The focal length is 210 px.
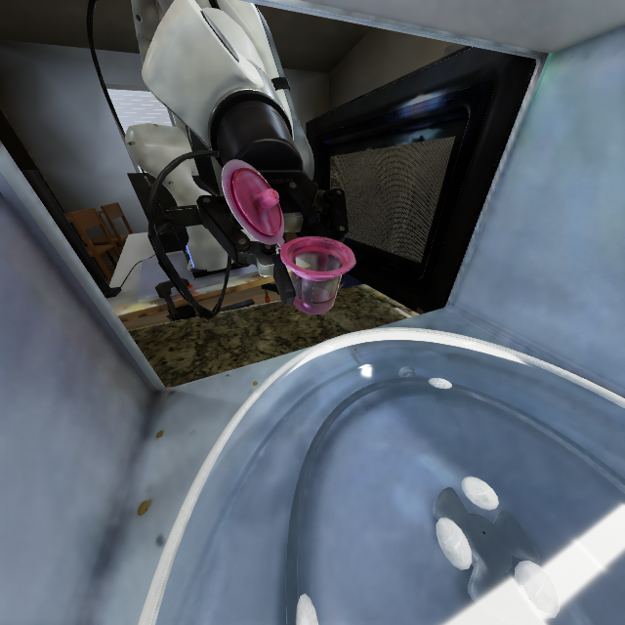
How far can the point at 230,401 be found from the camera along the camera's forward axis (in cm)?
15.5

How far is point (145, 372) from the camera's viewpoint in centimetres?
15.2

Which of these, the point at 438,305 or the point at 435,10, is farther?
the point at 438,305

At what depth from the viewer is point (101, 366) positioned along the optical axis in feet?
0.39

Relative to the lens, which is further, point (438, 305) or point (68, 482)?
point (438, 305)

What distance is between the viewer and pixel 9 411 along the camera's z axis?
0.236 feet

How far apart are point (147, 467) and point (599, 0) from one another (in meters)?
0.33

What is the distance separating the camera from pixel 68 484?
86 mm

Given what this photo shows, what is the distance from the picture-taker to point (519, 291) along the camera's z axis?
18.6 cm

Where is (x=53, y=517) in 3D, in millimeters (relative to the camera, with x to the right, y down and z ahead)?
(-97, 77, 78)

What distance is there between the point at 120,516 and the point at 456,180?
14.18 inches

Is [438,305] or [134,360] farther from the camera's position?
[438,305]

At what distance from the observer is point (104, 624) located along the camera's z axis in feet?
0.26

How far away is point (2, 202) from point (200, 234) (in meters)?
0.66

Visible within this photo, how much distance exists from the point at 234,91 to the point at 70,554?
299 millimetres

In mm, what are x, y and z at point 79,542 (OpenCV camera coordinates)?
(-95, 94, 85)

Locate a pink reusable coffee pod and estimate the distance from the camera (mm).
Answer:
(311, 263), 170 mm

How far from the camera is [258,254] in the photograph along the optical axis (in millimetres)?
162
